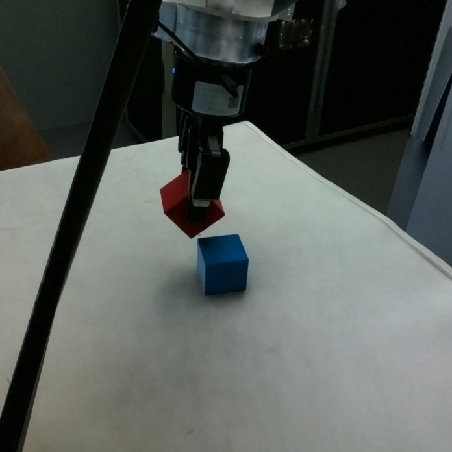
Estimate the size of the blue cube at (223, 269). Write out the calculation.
True size ~ 6.8 cm
Endpoints: (219, 235), (226, 293)
Size in the image = sqrt((226 - 219)**2 + (293 - 235)**2) = 58 px
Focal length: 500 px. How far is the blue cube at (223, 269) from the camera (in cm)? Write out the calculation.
Depth = focal length * true size / size in the image = 500 * 6.8 / 58 = 58.6 cm
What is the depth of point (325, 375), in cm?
50.9
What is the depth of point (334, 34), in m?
2.17
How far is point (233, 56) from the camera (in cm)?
44.4
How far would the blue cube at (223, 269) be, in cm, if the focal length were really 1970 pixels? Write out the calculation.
Depth = focal length * true size / size in the image = 1970 * 6.8 / 58 = 231.0 cm
